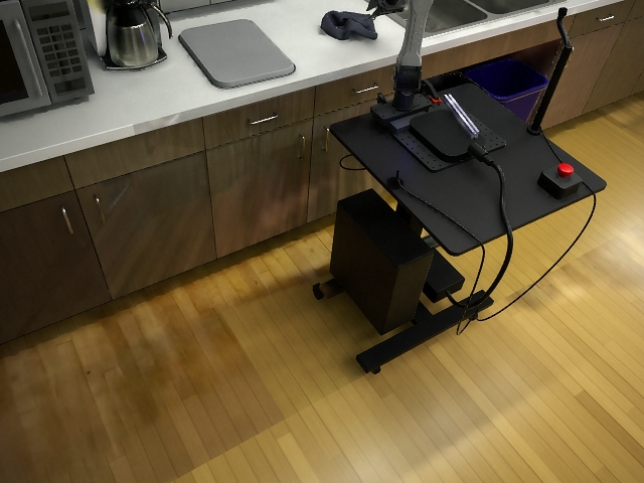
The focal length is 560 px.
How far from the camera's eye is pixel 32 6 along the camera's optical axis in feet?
4.756

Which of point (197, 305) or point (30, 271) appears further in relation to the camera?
point (197, 305)

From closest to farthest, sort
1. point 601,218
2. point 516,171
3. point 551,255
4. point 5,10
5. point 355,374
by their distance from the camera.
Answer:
point 5,10
point 516,171
point 355,374
point 551,255
point 601,218

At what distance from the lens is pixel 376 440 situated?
191.2 cm

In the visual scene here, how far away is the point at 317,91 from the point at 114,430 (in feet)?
4.440

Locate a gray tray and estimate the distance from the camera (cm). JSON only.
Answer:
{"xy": [248, 48], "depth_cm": 195.0}

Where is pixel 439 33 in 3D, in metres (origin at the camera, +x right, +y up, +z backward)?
(0.452, 0.802, -2.162)

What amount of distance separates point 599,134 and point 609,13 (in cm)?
78.9

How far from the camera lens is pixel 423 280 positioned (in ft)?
6.388

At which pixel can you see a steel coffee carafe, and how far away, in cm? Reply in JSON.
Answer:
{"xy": [129, 23], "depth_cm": 173.9}

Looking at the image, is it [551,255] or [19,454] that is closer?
[19,454]

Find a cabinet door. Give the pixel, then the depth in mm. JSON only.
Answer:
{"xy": [278, 158], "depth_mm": 2103}

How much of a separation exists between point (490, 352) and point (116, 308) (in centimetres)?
147.9

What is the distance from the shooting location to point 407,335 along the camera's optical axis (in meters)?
2.107

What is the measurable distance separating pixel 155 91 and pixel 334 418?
1245mm

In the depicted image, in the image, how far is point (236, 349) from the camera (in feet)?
6.950

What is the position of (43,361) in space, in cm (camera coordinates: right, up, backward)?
(-100.8, -43.6, -202.9)

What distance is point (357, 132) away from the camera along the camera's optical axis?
1.763 meters

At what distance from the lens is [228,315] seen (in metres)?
2.223

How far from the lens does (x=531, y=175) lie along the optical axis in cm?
167.1
